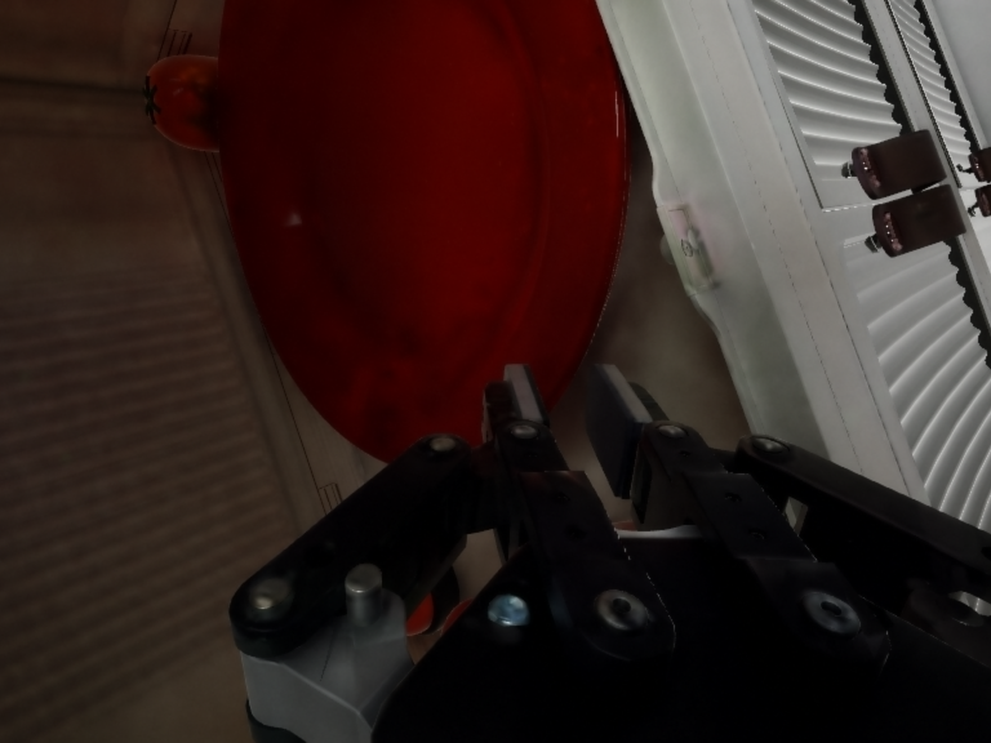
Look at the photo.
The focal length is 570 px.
Q1. What advance is still needed to bring the fingertips level with the toy tomato seen at (183,101) in millimetres?
A1. 195 millimetres

Q2. Moving forward 50 millimetres along where it's aimed, does the hand stay short of pixel (712,345)? Answer yes or no.
A2. No

Q3. Along the approach vector, what's the offset from the TCP to pixel (321,257) in millimetres?
A3. 178 millimetres

Q4. Relative to the gripper, how far over to the left or right is the toy tomato seen at (183,101) in millimetres?
A4. 168 millimetres to the left

